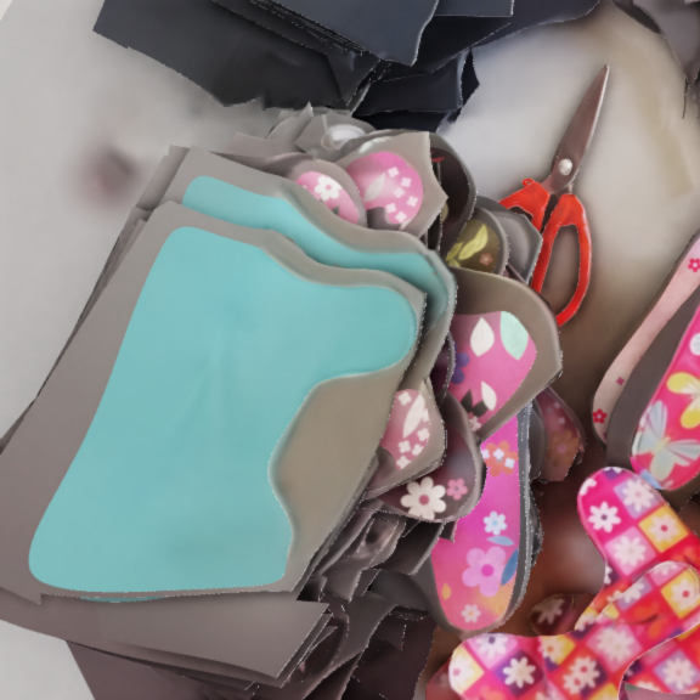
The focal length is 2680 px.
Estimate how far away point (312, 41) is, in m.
1.900
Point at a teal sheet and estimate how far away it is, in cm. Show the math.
Pixel: (246, 378)
Endpoints: (126, 597), (282, 234)
Size in the image = √((282 - 126)² + (597 - 234)²) = 395 px
True size ≈ 26.1 cm
Distance from the camera = focal length · true size / size in the image = 2680 · 26.1 / 395 = 177.1 cm
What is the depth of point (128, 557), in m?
1.768
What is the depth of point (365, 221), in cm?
180.8
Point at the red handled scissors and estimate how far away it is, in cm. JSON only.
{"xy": [575, 135], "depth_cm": 194.5}
